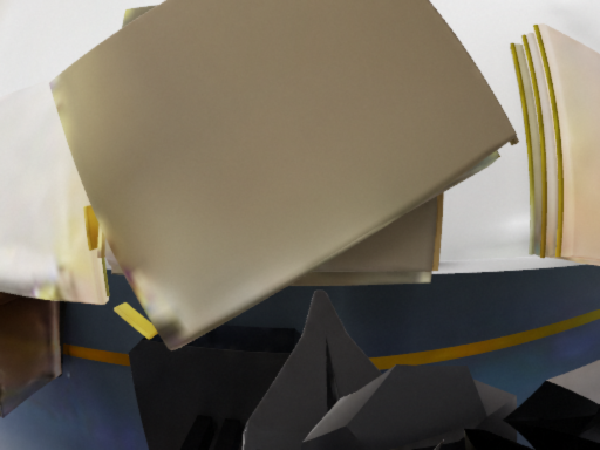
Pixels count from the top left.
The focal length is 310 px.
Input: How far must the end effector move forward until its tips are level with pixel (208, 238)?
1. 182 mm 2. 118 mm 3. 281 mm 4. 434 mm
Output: 2
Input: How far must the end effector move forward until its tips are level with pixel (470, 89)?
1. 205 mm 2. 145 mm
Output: 1
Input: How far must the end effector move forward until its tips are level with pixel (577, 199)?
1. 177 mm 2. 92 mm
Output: 1
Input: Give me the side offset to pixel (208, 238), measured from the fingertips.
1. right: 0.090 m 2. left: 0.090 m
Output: 2
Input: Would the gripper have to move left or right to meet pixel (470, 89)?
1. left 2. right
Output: 2
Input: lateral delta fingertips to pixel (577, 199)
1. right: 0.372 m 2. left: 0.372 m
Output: 1
